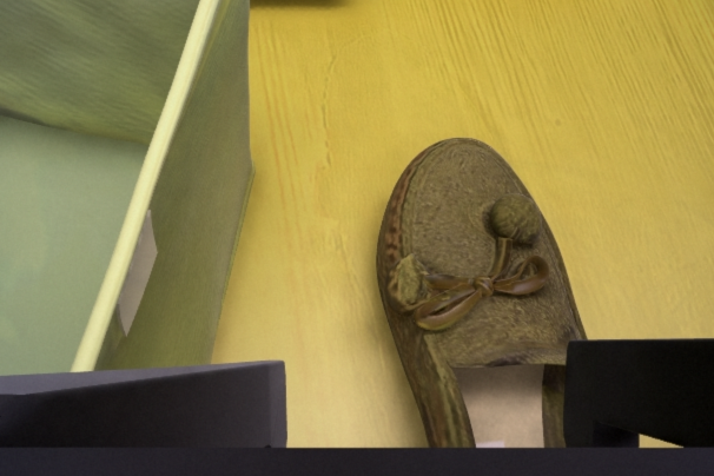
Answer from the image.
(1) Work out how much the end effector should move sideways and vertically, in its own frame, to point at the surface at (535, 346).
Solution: 58 mm right and 69 mm down
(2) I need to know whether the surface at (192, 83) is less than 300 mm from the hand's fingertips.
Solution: yes
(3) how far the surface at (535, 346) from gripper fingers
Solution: 213 mm
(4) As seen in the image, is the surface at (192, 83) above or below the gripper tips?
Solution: above
